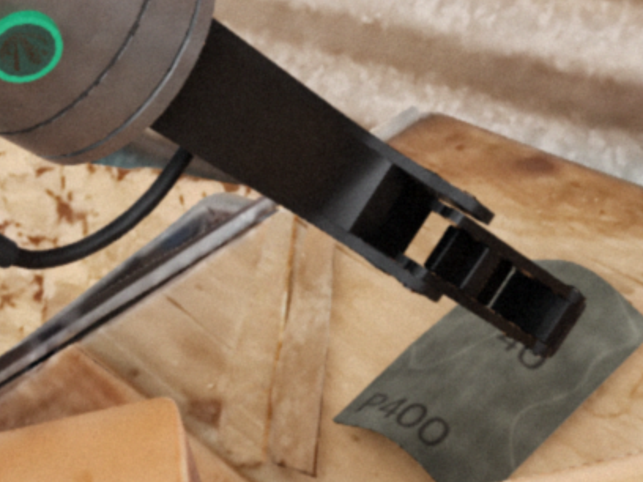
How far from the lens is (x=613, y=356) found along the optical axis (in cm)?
41.4

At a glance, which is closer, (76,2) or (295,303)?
(76,2)

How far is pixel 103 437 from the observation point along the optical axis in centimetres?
11.9

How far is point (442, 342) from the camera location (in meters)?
0.423

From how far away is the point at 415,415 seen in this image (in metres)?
0.387

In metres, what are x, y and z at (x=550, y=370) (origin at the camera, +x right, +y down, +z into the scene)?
(0.082, 0.047, 0.405)

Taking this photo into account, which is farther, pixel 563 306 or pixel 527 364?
pixel 527 364

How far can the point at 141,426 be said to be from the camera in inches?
4.69

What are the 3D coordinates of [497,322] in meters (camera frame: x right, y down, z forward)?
(0.042, 0.019, 0.270)

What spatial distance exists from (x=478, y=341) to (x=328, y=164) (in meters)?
0.179

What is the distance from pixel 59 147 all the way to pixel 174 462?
10.8 cm

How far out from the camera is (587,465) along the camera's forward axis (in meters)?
0.129

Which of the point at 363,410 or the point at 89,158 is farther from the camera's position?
the point at 363,410

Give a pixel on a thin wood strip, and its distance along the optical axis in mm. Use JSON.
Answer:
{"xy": [311, 295], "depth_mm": 452}

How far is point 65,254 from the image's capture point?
23.7cm

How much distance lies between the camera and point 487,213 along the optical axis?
257 mm

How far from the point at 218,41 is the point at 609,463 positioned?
0.121m

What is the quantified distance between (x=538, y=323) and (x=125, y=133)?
12.3 cm
